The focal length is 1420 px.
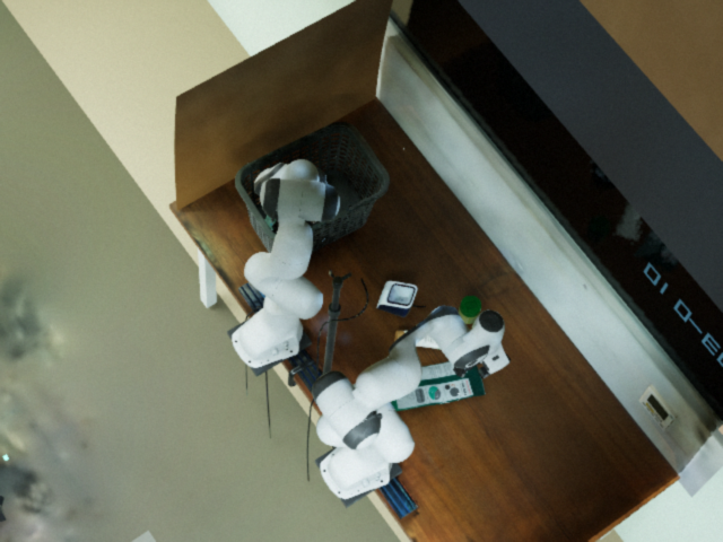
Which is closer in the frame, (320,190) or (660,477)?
(320,190)

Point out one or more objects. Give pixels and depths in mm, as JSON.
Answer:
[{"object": "barcode scanner", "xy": [402, 293], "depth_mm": 4540}, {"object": "grey plastic basket", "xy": [358, 210], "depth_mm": 4489}]

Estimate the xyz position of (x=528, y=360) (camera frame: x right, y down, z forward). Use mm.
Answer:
(530, 285, 4528)

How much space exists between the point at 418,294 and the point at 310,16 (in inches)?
45.01

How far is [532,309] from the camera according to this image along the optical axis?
4607 mm

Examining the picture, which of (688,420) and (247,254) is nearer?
(688,420)

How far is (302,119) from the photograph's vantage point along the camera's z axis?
15.420 feet

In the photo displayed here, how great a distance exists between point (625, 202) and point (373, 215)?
105.8 centimetres

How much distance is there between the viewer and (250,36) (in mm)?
5710

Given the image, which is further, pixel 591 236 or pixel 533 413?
pixel 533 413

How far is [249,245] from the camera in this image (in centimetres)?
462.8

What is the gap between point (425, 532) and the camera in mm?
4259

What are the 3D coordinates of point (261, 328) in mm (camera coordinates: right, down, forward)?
(-305, 174, 4346)

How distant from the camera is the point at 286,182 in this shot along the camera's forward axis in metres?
3.910

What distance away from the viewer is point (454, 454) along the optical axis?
4.373m

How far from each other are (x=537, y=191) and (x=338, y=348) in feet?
2.610

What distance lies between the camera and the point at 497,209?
454.0 centimetres

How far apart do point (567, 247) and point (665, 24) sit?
111.8 centimetres
